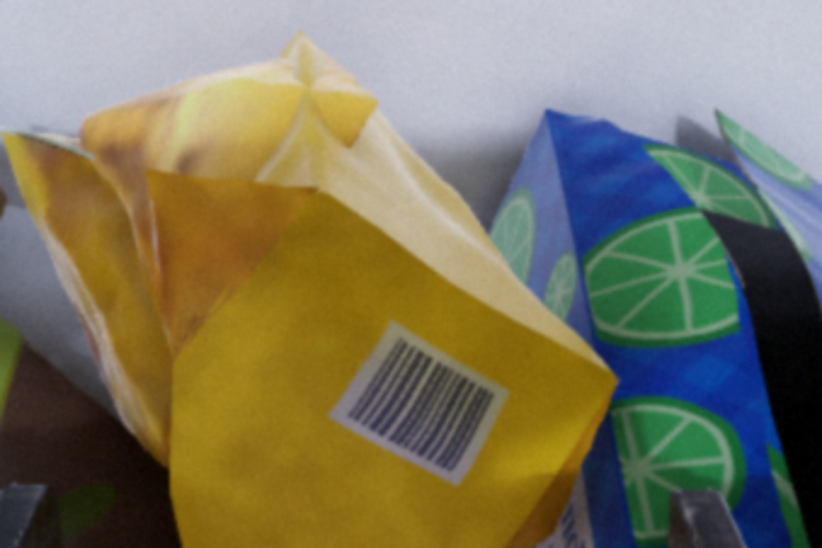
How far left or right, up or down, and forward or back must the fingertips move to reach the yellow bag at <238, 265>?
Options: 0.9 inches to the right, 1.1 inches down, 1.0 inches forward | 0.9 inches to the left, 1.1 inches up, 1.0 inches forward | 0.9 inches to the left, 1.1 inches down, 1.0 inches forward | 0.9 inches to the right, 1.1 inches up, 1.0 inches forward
0.9 inches to the left, 1.1 inches up, 1.0 inches forward
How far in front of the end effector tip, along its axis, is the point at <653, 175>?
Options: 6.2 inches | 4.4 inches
4.4 inches
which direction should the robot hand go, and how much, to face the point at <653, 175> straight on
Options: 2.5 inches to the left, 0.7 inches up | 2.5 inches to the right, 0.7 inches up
2.5 inches to the right, 0.7 inches up
